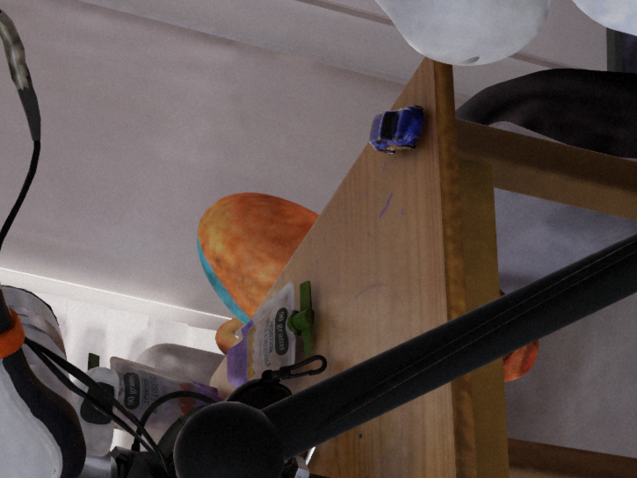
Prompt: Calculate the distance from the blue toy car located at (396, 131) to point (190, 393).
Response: 32 cm

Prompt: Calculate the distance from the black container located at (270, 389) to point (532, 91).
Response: 108 cm

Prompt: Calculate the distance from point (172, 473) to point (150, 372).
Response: 69 cm

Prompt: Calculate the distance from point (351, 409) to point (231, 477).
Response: 7 cm

